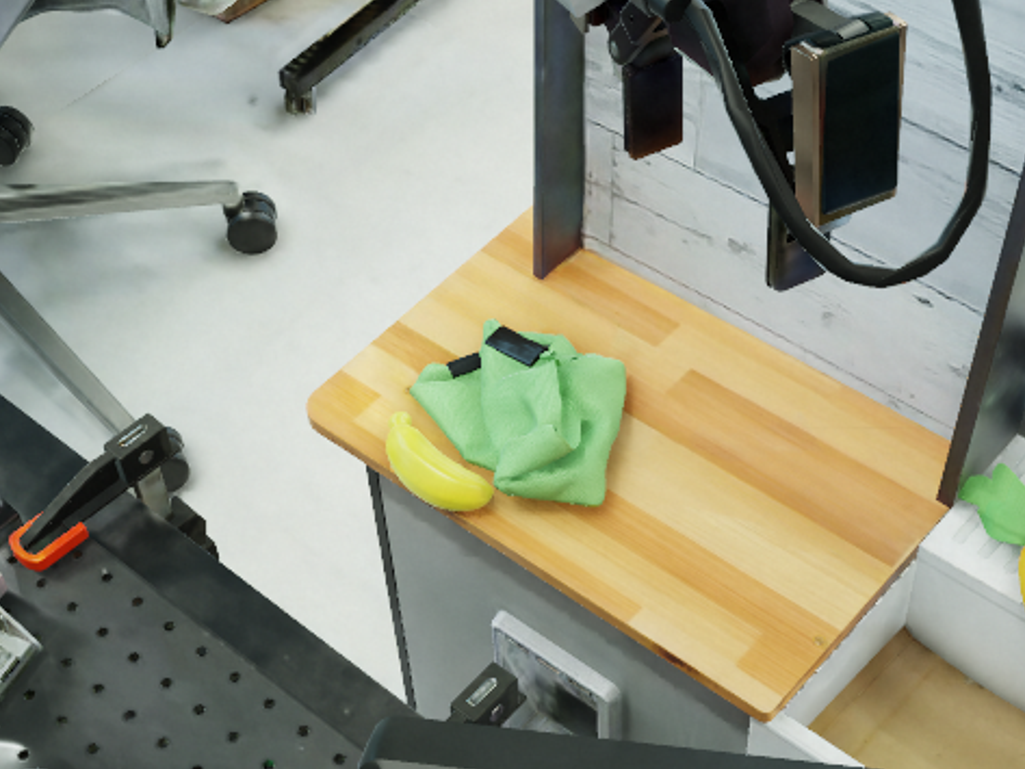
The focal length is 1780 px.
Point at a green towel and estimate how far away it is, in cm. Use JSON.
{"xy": [534, 416], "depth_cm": 116.2}
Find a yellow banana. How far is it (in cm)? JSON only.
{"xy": [434, 466], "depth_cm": 115.1}
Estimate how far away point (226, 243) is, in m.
2.191
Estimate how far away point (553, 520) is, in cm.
115.5
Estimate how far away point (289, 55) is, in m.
2.418
